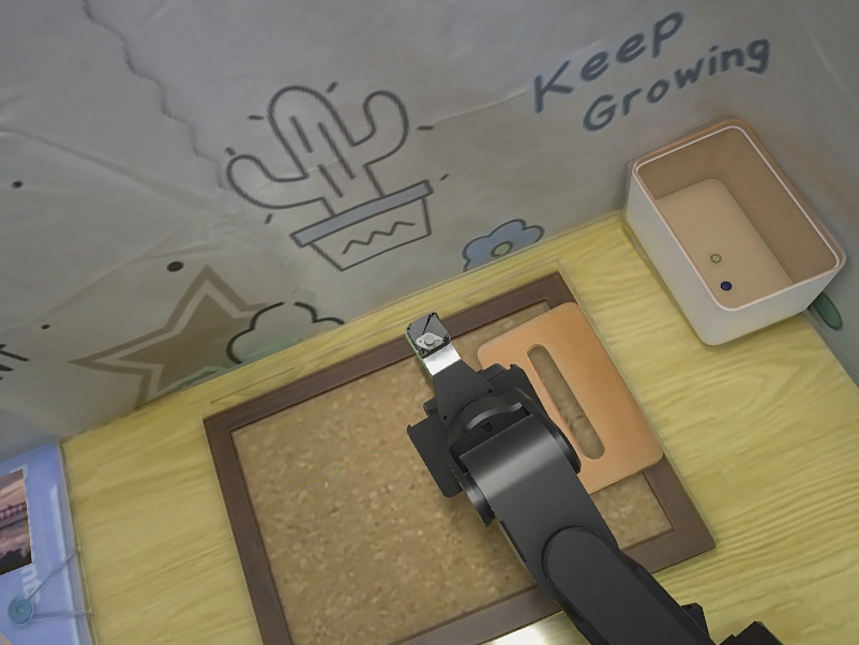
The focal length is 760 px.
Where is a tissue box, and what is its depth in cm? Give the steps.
Location: (757, 246)
Edges: (675, 141), (785, 319)
Apparent size = sqrt((785 - 675)^2 + (319 - 141)^2) = 209 px
True size: about 20.0 cm
Distance = focal length * true size / apparent size = 760 * 20.0 / 209 = 72.7 cm
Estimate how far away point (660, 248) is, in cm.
75.3
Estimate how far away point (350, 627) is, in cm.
69.0
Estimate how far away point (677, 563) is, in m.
0.655
